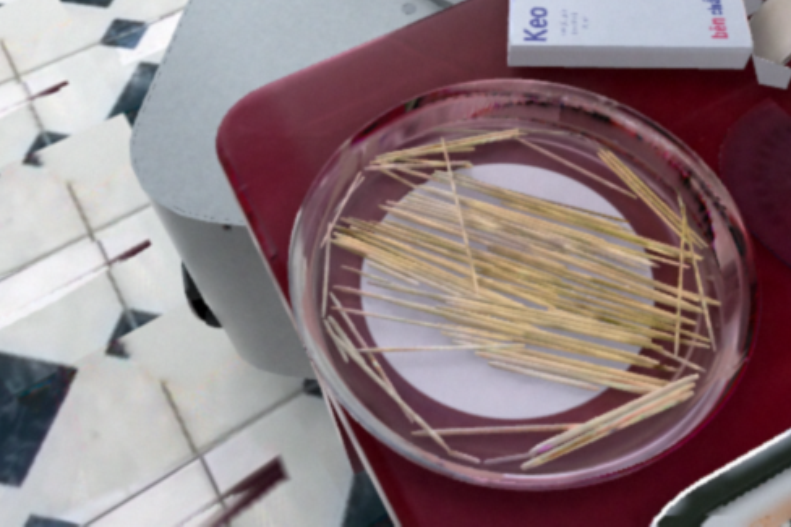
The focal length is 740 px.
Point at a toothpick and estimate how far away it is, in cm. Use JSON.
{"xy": [613, 422], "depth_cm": 22.2}
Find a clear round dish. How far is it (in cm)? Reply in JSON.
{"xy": [527, 164], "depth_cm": 28.3}
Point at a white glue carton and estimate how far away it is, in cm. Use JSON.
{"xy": [548, 17], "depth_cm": 31.3}
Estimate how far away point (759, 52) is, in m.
0.312
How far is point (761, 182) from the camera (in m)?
0.276
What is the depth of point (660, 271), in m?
0.255
